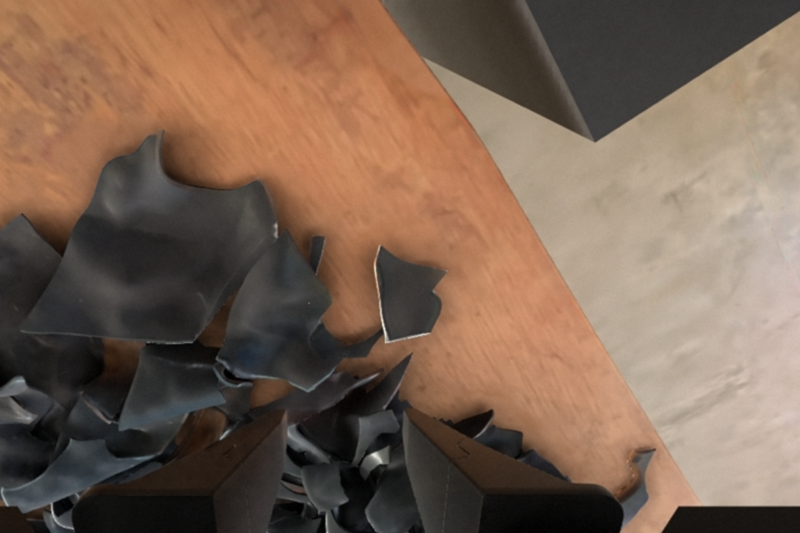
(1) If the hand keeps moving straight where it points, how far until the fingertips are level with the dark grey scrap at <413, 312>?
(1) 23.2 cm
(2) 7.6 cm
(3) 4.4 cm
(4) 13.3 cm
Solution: (2) 7.6 cm
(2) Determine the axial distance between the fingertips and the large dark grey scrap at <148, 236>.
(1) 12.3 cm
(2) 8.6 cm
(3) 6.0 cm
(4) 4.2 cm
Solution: (2) 8.6 cm
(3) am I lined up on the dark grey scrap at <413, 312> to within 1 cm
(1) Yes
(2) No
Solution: (2) No
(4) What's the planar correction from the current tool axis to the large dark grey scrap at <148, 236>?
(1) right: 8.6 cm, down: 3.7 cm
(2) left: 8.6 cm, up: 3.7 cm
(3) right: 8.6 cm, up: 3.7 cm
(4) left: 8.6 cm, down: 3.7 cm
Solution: (2) left: 8.6 cm, up: 3.7 cm
